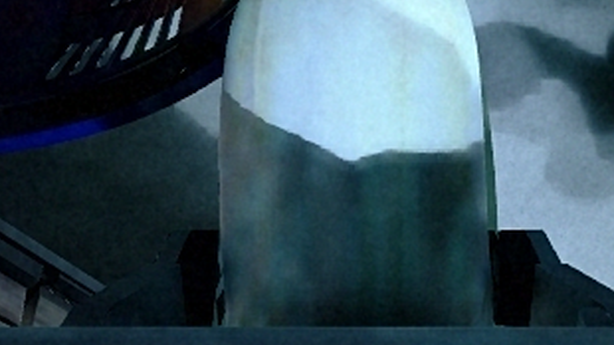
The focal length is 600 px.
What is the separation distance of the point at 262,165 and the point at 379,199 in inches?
0.98

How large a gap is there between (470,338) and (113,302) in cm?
7.3

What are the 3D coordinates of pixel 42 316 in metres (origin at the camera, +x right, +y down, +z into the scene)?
(-0.129, 0.067, 0.328)

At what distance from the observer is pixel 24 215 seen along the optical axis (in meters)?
0.787

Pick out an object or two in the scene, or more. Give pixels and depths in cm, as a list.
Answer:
- white green napa cabbage (306, 92): 11.9 cm

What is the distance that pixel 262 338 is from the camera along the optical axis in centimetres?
11.2

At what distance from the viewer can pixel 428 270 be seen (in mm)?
126

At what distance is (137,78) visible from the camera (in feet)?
1.096

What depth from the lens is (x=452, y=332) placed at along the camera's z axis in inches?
4.37

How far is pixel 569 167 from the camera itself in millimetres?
790

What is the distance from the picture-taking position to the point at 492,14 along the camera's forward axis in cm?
68.2

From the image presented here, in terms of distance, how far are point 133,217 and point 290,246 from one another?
70.2 cm

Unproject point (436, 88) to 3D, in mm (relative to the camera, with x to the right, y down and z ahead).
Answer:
(27, -18, 121)

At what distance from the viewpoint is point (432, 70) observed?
0.394 feet
